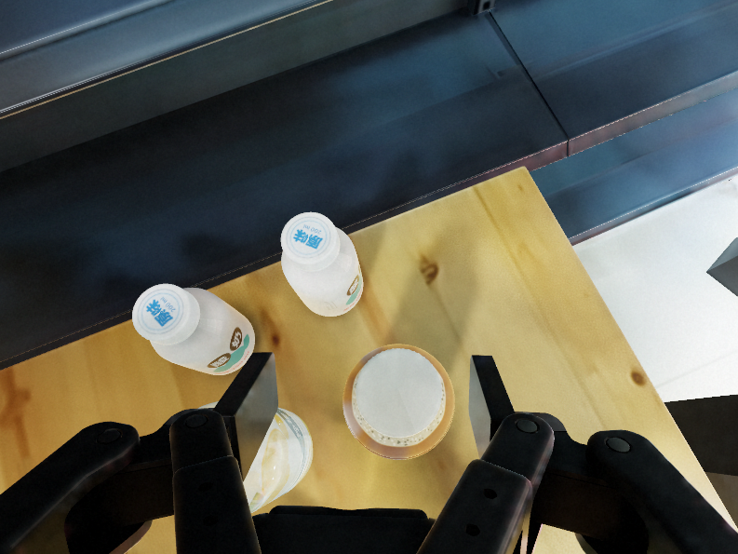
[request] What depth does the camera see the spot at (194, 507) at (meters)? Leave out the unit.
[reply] 0.082
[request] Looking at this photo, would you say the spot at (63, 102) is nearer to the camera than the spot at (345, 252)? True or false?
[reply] False.
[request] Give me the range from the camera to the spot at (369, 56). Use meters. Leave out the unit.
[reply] 0.787
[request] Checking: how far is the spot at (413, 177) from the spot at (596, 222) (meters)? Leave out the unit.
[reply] 0.592
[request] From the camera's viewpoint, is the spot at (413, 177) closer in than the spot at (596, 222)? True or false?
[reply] True.
